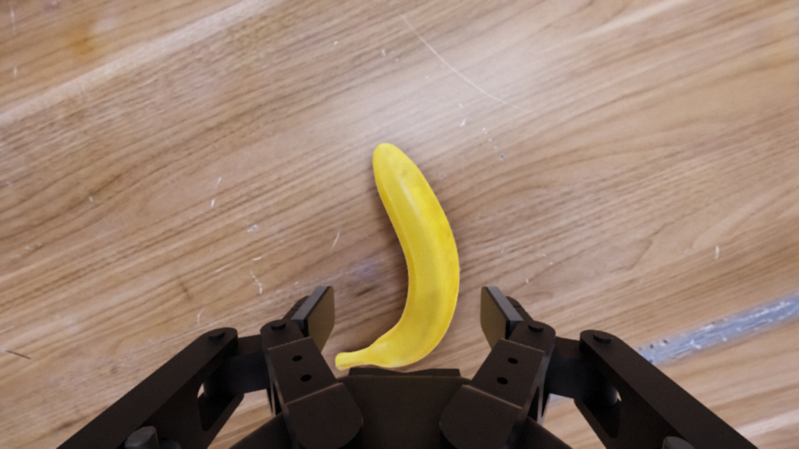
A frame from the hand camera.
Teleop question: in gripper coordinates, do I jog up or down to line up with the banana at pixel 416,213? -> up
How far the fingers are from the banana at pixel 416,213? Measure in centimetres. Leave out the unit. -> 6.1
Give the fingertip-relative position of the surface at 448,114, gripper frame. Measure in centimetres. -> 2.8 to the right, 10.6 up, 8.3 forward
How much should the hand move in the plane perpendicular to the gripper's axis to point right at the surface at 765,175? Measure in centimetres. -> 25.8 to the right, 6.3 up
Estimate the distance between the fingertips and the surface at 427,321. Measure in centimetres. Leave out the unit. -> 6.0
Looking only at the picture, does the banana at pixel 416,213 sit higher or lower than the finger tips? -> higher
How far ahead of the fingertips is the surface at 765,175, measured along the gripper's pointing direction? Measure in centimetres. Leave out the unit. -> 8.6
